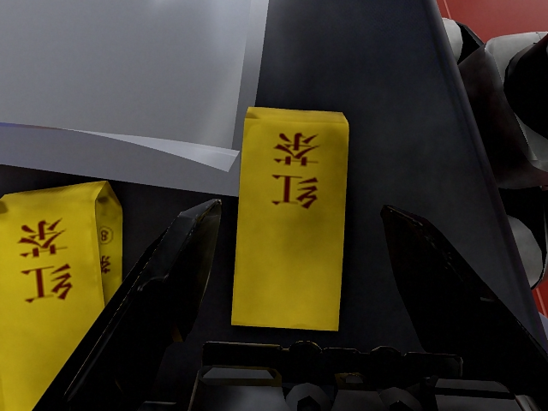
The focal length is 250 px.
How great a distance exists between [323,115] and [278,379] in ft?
0.46

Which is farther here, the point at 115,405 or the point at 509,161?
the point at 509,161

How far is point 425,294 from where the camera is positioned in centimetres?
7.3

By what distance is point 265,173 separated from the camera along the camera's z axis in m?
0.14

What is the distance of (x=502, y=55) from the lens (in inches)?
8.20

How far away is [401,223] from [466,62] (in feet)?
0.77

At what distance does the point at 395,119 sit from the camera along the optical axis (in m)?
0.17

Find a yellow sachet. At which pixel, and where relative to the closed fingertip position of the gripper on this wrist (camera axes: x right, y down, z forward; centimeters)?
(296, 235), offset (0.1, 1.5, 2.6)

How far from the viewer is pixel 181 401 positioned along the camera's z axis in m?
0.13

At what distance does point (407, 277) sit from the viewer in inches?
3.28

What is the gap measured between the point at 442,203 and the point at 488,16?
5.285 ft

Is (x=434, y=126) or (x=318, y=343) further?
(x=434, y=126)

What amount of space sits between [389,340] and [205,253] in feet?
0.36

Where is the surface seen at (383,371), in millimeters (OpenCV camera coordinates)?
(16, 24, 36)

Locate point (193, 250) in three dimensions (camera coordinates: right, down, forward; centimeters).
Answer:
(-2.4, 1.3, 7.4)

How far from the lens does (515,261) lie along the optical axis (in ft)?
0.47

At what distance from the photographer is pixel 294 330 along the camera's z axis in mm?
134

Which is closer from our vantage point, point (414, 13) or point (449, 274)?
point (449, 274)
